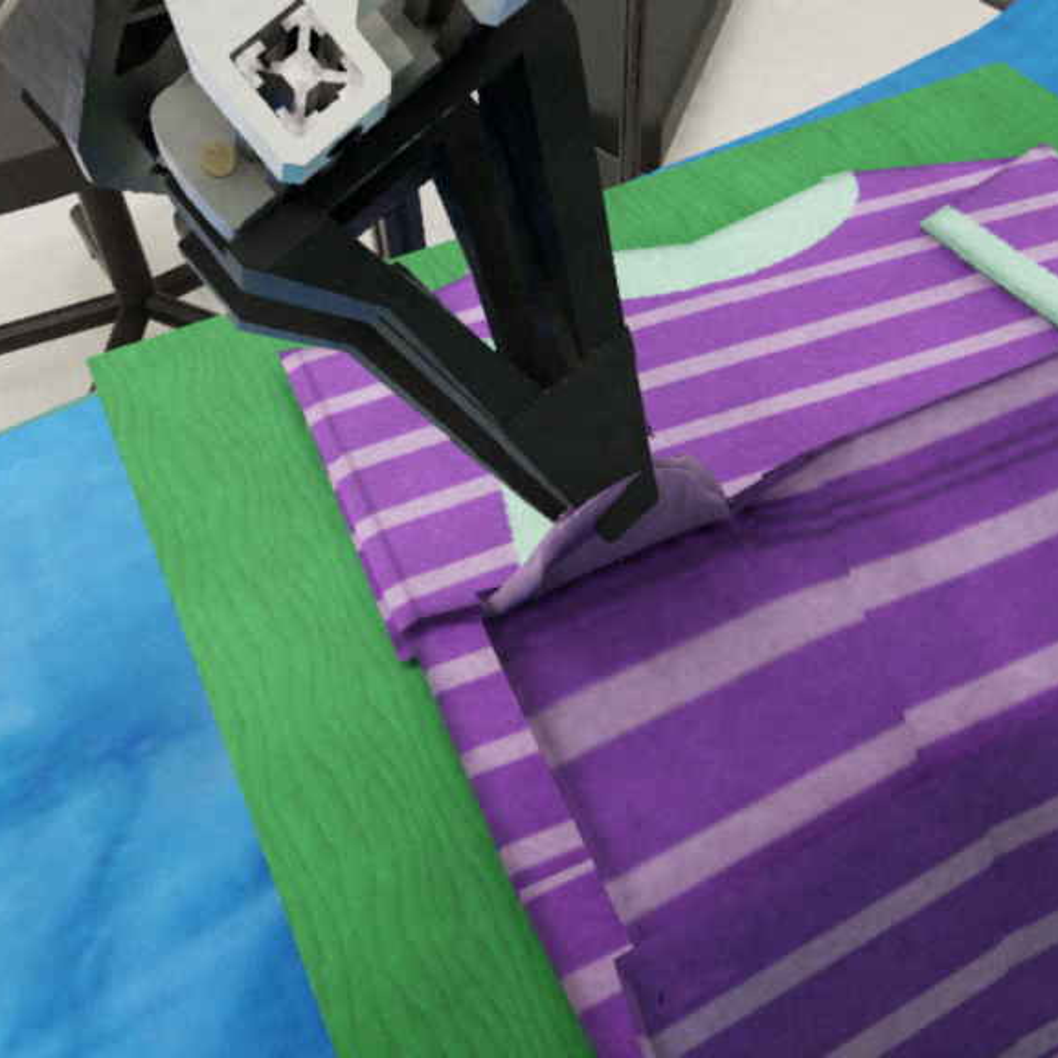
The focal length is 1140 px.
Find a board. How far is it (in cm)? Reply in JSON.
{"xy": [237, 432], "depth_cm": 36.0}
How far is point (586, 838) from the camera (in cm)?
18.7
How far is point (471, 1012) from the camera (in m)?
0.243
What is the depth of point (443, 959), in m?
0.250
